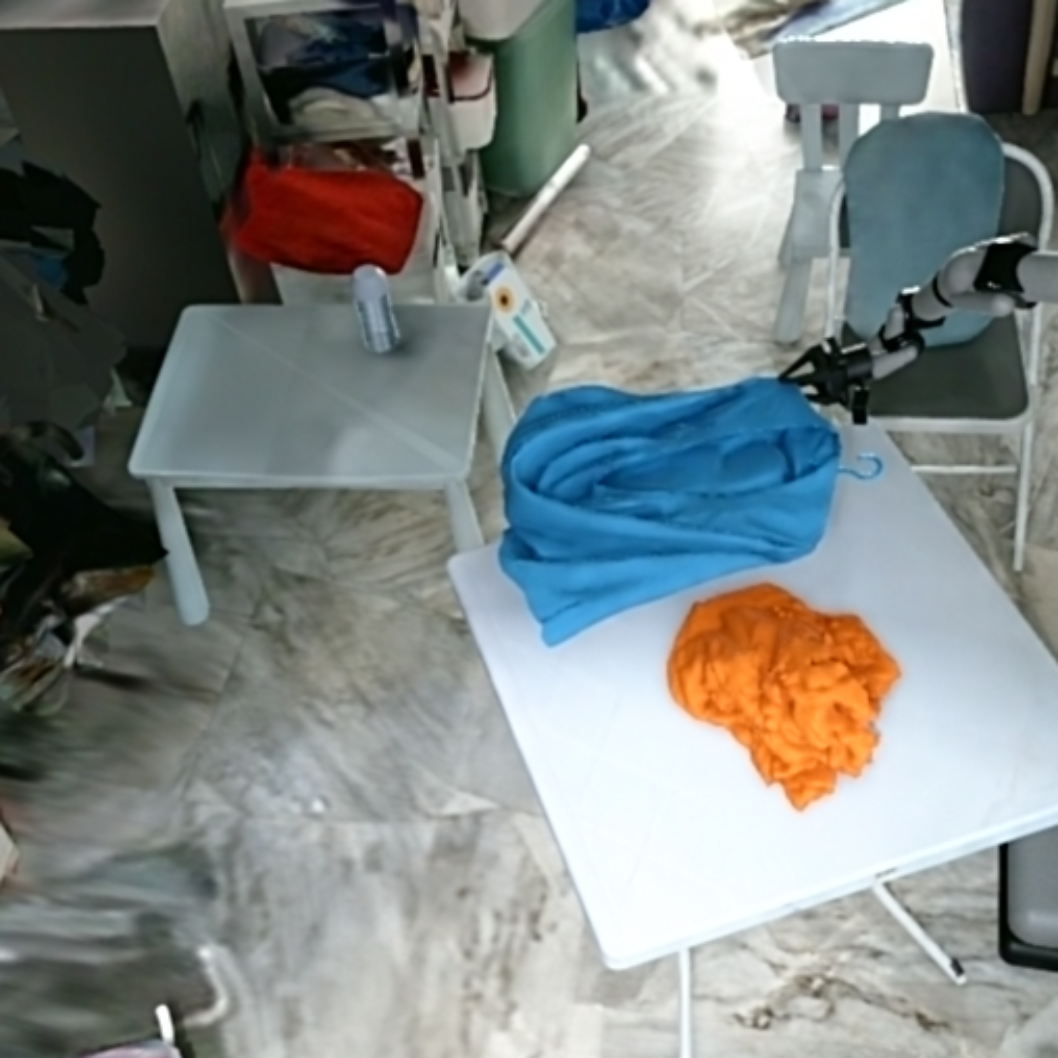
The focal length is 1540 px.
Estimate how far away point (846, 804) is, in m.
2.088
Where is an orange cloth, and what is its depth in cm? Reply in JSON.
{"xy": [792, 673], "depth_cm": 210.8}
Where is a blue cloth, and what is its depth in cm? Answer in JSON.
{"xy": [692, 502], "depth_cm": 229.5}
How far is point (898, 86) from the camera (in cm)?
350.5
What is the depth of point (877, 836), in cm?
205.0
